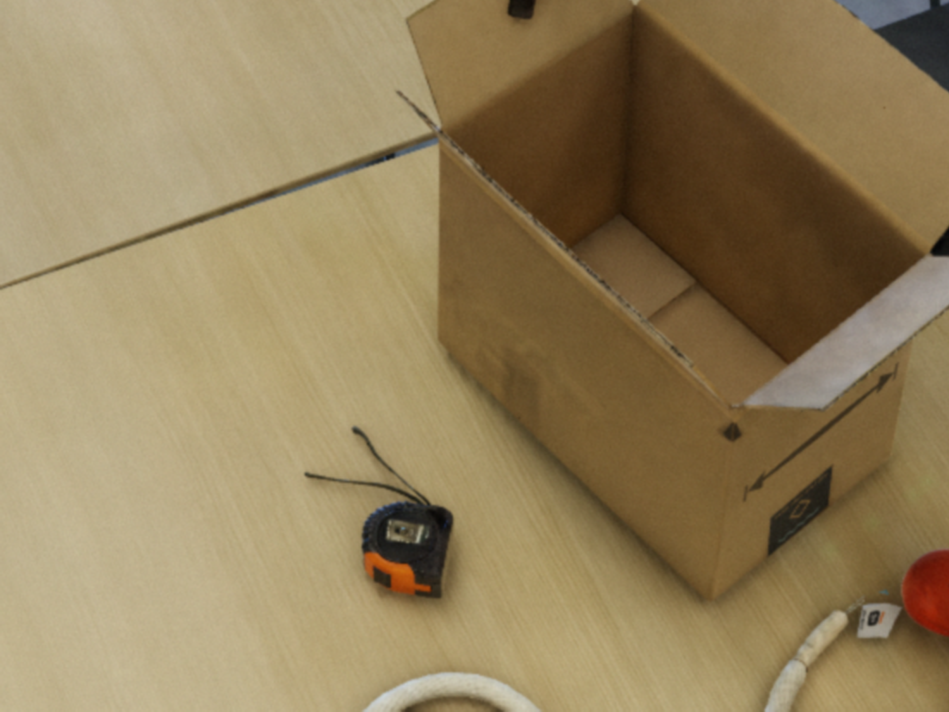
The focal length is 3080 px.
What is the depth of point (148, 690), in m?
2.353
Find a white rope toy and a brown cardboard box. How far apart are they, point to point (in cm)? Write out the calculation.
White rope toy: at (446, 685), depth ≈ 234.0 cm
Brown cardboard box: at (655, 212), depth ≈ 258.2 cm
Gap across the image ≈ 40.1 cm
Depth gap = 258.2 − 234.0 = 24.2 cm
Total distance = √(gap across the image² + depth gap²) = √(40.1² + 24.2²) = 46.8 cm
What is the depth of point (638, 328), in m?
2.243
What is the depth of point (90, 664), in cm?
236.7
